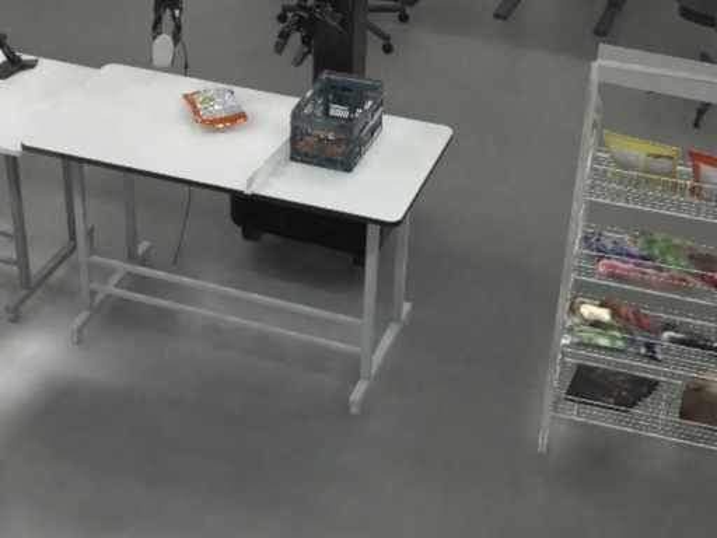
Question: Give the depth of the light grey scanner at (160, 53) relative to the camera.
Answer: 14.5 ft.

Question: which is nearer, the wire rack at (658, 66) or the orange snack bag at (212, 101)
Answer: The wire rack.

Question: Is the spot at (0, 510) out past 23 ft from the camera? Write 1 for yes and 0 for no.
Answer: 0

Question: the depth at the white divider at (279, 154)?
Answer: 13.9 ft.

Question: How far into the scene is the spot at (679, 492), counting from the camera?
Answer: 13.7 ft.

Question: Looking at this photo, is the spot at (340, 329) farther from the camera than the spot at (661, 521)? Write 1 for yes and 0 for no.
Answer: 1

